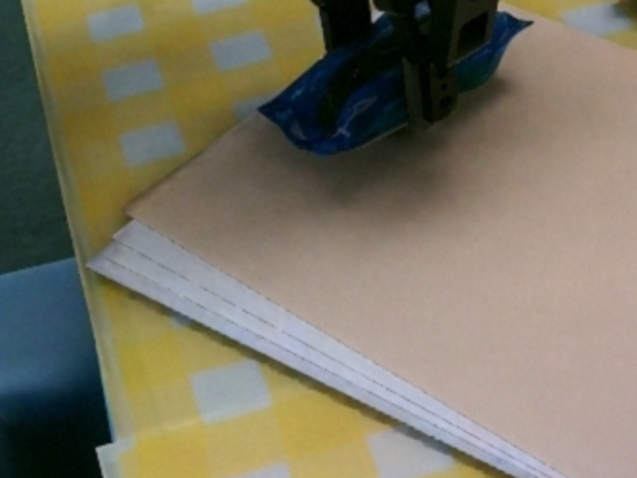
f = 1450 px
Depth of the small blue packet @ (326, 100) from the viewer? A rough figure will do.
About 61 centimeters
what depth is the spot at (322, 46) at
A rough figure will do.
About 71 centimeters
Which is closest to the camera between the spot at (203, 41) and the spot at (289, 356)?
The spot at (289, 356)
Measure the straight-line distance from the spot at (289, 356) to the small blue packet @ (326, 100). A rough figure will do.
About 12 centimeters
